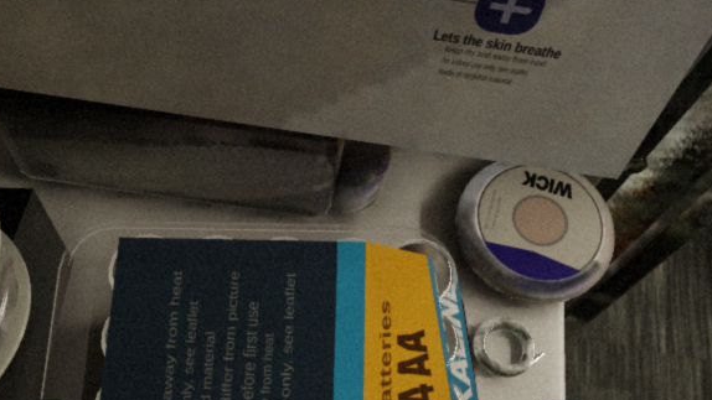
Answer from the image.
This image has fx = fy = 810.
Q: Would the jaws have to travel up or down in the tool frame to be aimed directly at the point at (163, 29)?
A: up
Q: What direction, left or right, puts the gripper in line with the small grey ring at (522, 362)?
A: right
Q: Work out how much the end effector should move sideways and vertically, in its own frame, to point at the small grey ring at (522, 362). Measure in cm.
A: right: 5.8 / down: 1.6
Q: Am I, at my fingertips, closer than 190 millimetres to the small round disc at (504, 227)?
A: Yes
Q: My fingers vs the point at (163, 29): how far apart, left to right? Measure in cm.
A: left: 2.8
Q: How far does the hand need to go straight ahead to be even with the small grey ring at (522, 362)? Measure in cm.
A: 4.2
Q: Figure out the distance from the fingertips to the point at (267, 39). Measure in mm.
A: 73
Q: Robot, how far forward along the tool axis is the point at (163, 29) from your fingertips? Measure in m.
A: 0.021
